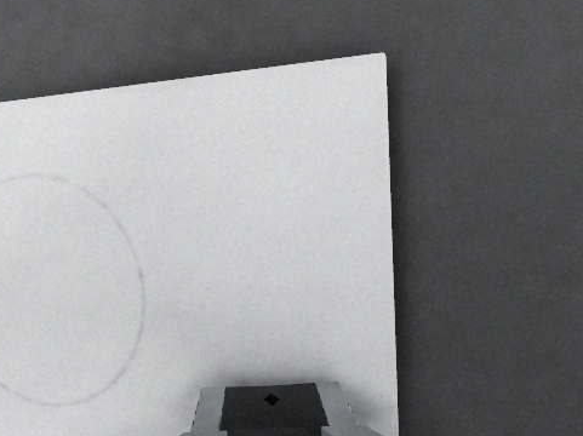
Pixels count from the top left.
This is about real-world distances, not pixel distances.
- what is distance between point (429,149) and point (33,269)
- 10.2 centimetres
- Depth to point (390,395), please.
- 8.5 centimetres
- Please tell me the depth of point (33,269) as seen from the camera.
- 9.6 centimetres
